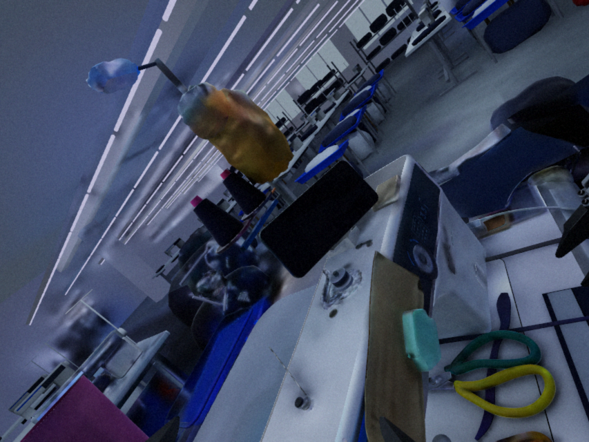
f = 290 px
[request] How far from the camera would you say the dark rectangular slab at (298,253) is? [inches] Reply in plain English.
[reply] The dark rectangular slab at (298,253) is at a depth of 13.9 in.
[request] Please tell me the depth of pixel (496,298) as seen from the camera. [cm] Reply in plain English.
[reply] Pixel (496,298) appears at a camera distance of 44.8 cm.
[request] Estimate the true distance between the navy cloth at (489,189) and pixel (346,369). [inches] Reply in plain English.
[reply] The Euclidean distance from the navy cloth at (489,189) to pixel (346,369) measures 21.5 in.
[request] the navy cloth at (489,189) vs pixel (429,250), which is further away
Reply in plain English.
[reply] Comparing pixel (429,250) and the navy cloth at (489,189), the more distant object is the navy cloth at (489,189).
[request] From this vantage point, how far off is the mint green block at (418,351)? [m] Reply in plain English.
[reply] The camera sees the mint green block at (418,351) at a depth of 0.255 m.
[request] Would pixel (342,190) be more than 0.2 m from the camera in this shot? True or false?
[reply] true
